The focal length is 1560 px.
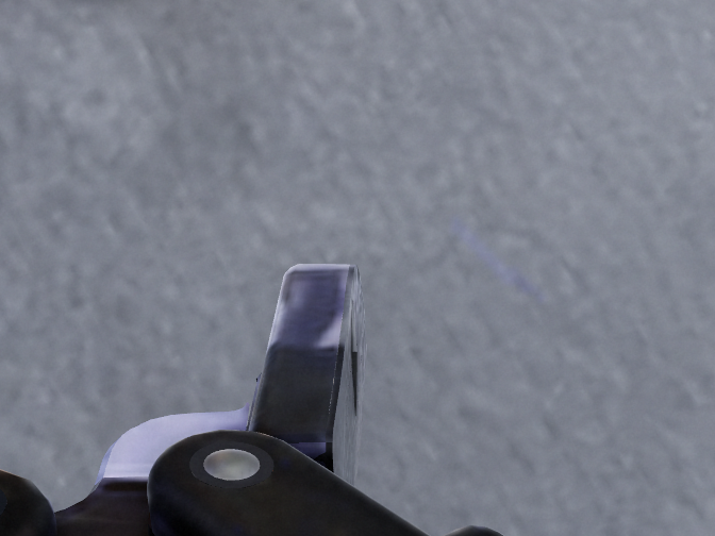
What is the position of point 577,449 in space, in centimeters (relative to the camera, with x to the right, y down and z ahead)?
(3.4, 2.8, 23.8)

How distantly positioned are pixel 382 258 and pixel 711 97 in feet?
0.189

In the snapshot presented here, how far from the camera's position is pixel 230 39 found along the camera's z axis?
0.810 feet

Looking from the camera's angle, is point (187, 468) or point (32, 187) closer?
point (187, 468)

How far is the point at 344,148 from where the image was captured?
0.245 m

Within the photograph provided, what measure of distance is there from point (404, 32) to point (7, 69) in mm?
63

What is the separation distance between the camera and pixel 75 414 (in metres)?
0.242

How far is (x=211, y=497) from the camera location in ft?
0.362

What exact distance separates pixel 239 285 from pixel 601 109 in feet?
0.207

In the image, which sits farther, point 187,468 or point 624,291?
point 624,291

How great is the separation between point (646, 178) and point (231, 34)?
0.227 feet

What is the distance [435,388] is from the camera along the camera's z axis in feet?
0.787

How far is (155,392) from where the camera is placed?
0.242 m

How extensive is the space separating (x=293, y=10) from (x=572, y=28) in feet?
0.145

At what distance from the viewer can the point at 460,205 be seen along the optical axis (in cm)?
24.3

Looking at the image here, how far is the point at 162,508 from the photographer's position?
4.40 inches

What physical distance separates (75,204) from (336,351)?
0.118 metres

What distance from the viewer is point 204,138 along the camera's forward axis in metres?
0.246

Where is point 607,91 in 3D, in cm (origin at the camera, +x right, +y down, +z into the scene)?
(3.9, -2.8, 24.3)

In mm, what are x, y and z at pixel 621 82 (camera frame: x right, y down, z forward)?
(42, -29, 243)

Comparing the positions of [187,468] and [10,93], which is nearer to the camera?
[187,468]
